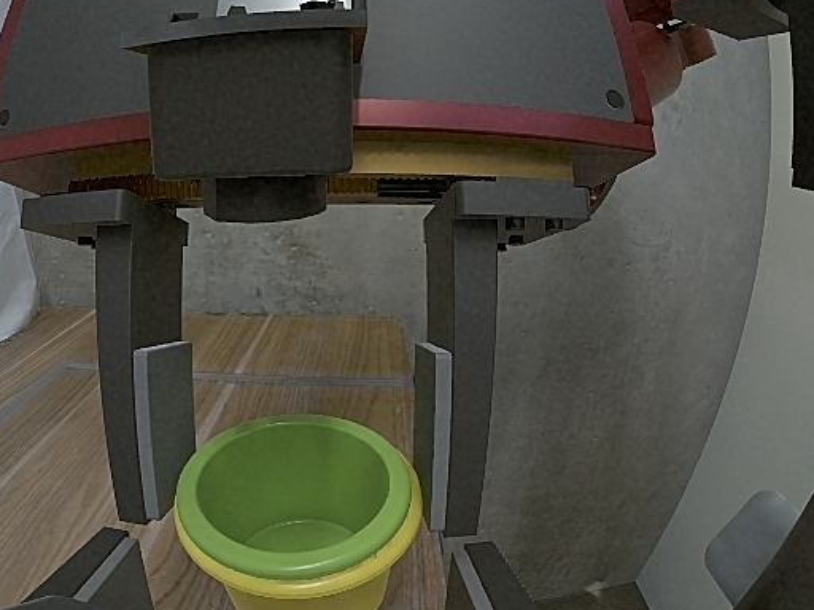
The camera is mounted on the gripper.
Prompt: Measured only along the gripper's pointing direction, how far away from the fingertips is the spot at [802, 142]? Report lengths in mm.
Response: 55 millimeters

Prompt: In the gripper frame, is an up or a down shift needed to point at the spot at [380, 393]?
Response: down

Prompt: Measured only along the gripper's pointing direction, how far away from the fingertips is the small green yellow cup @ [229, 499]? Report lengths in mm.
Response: 20 millimeters

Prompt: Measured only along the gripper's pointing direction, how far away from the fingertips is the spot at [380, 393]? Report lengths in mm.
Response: 421 millimeters

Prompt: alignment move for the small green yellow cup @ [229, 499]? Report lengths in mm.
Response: left: 17 millimeters, up: 15 millimeters

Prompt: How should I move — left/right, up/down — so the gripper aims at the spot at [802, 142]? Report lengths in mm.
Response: right: 249 millimeters, up: 144 millimeters

